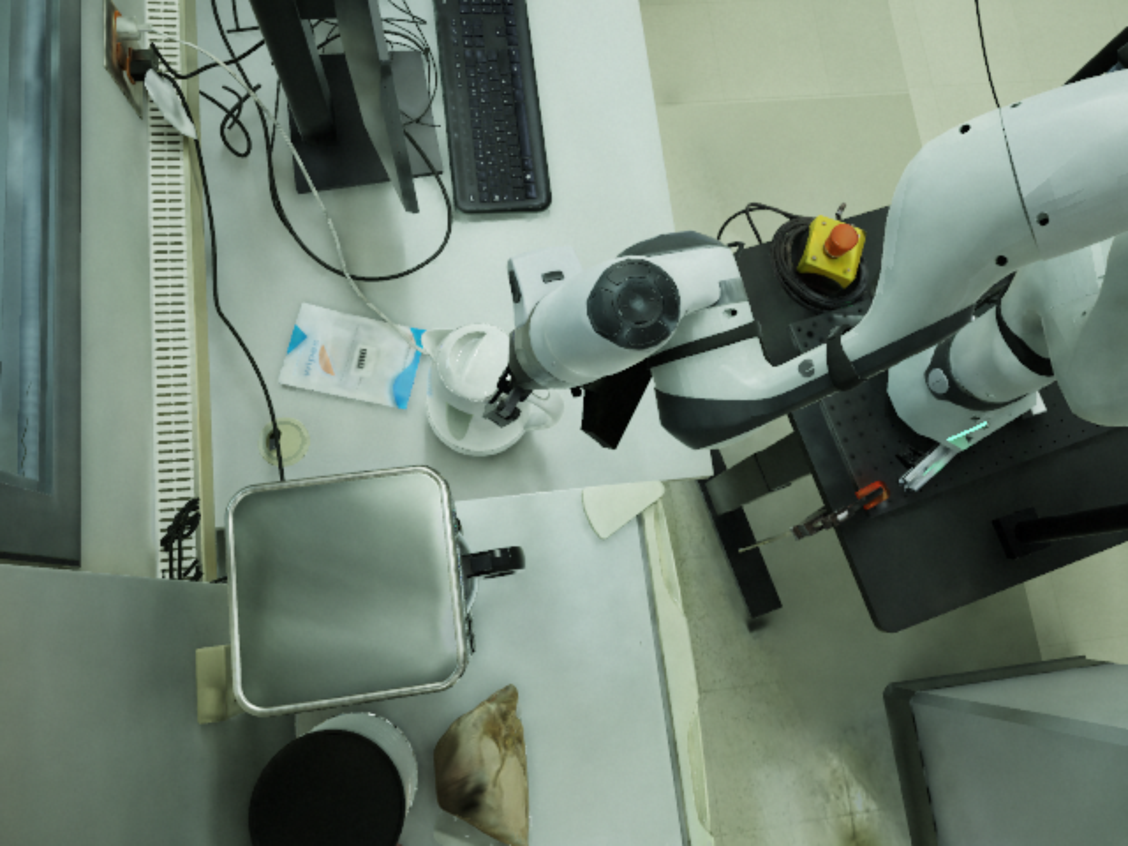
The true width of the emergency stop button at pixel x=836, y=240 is 89 millimetres.
